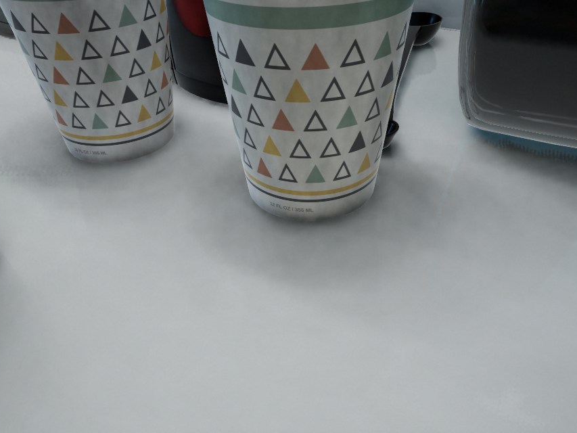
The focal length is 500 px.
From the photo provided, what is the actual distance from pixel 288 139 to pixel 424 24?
0.27m

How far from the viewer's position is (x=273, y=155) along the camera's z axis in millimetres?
189

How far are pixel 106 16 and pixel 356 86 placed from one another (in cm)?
11.6

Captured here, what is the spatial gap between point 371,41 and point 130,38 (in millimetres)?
117

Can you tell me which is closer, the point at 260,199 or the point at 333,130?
the point at 333,130

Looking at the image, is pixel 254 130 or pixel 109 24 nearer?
pixel 254 130

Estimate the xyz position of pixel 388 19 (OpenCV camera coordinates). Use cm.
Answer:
(3.2, -6.3, 16.0)

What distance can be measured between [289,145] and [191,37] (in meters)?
0.15

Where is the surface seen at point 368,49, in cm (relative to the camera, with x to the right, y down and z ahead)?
(2.6, -5.4, 16.2)

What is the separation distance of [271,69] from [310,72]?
0.043ft

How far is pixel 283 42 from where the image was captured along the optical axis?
156 millimetres

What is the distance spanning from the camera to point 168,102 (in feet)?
0.85

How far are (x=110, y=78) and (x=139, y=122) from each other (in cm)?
2.8

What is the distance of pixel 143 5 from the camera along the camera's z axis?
0.717 ft

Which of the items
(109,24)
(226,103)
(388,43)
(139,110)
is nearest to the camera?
(388,43)

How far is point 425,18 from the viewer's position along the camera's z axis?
0.40 m

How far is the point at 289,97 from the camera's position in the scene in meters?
0.17

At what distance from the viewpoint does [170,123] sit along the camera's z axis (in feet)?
0.88

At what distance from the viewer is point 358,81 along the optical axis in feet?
0.55

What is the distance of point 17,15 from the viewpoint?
8.21 inches

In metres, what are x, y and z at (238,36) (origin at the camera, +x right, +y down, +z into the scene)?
(-0.016, -0.059, 0.162)

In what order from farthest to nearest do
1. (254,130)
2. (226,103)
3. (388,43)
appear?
(226,103)
(254,130)
(388,43)

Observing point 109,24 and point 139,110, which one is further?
point 139,110
